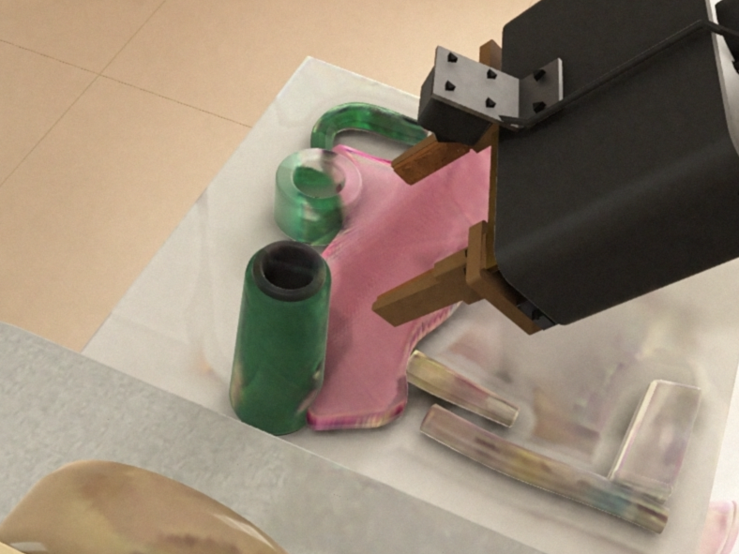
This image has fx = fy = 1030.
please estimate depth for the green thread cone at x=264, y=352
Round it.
47 centimeters

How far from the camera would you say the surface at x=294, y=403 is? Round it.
50 centimeters

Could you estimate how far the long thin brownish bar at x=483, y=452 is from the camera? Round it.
51 centimeters

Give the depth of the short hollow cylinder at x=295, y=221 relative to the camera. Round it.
59 centimeters

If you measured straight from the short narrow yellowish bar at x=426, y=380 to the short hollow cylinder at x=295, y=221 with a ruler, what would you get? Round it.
12 centimeters

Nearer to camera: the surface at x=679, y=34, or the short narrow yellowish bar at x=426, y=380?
The surface at x=679, y=34

